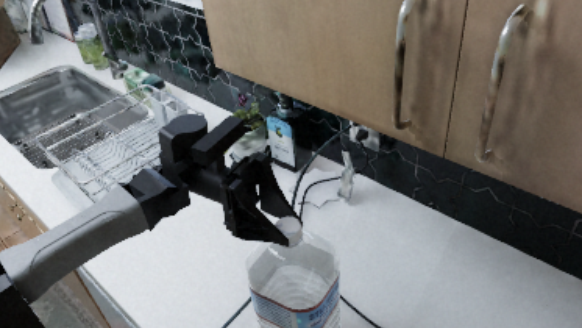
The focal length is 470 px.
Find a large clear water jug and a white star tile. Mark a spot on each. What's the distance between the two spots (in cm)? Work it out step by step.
Large clear water jug: at (305, 299), depth ~ 67.5 cm
White star tile: at (319, 197), depth ~ 115.6 cm
Offset across the image ~ 14.1 cm
Depth offset = 115.6 - 67.5 = 48.1 cm
Total distance = sqrt(offset across the image**2 + depth offset**2) = sqrt(14.1**2 + 48.1**2) = 50.1 cm
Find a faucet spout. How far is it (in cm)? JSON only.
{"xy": [33, 25], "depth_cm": 152.1}
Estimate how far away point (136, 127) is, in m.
1.518
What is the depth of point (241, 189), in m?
0.641
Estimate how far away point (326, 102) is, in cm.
67.7
